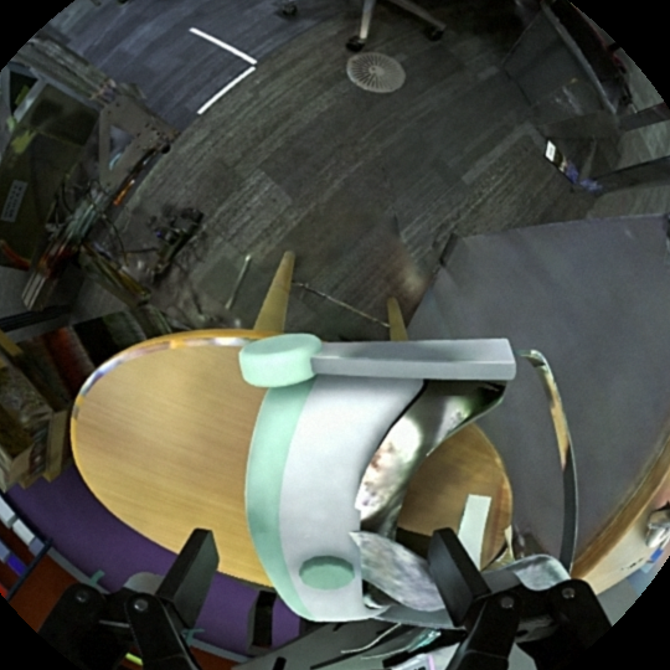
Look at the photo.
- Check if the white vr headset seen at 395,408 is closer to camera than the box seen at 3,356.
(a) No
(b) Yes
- (b) Yes
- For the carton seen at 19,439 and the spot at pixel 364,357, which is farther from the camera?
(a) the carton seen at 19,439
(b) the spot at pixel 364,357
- (a) the carton seen at 19,439
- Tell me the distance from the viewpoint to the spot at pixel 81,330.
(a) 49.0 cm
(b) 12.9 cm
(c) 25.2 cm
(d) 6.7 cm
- (a) 49.0 cm
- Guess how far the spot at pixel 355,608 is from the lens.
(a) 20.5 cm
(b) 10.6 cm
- (b) 10.6 cm
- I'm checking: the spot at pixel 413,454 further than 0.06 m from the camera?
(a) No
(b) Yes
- (b) Yes
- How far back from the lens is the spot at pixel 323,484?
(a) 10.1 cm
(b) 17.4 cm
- (a) 10.1 cm
